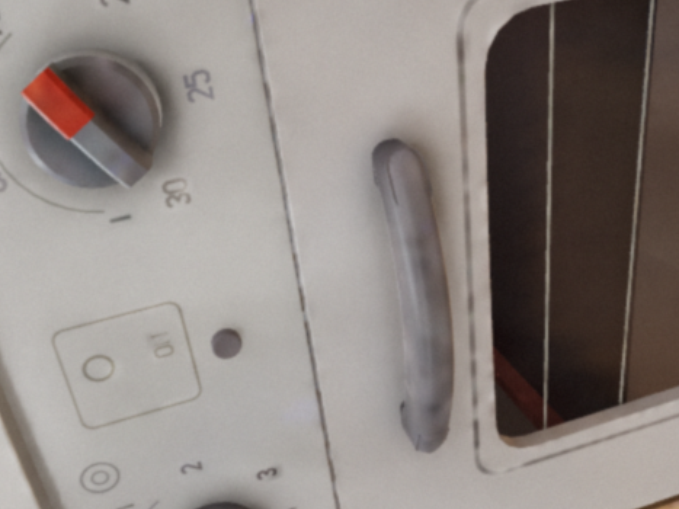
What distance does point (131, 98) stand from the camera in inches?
5.95

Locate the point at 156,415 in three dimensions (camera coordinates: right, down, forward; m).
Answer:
(-0.070, 0.058, 0.218)

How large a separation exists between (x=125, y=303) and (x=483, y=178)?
0.133 m

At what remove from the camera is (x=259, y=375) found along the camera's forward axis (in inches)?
8.86

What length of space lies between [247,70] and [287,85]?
0.51 inches

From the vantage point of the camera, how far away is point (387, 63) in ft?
0.601

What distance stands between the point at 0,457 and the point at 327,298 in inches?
4.87

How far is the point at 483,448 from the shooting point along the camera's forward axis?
0.280 metres

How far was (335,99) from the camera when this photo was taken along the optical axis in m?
0.183

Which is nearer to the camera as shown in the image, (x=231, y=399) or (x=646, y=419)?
(x=231, y=399)

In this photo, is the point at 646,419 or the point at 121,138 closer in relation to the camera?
the point at 121,138

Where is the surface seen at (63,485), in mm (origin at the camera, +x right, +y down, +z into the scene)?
(-105, 84, 219)

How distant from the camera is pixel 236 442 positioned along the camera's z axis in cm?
23.6

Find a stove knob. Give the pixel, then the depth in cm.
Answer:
(102, 140), 14.5 cm

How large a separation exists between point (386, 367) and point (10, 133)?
16.1 cm

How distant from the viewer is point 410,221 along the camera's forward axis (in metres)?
0.188

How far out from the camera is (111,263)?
18.6 cm

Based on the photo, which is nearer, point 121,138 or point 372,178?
point 121,138
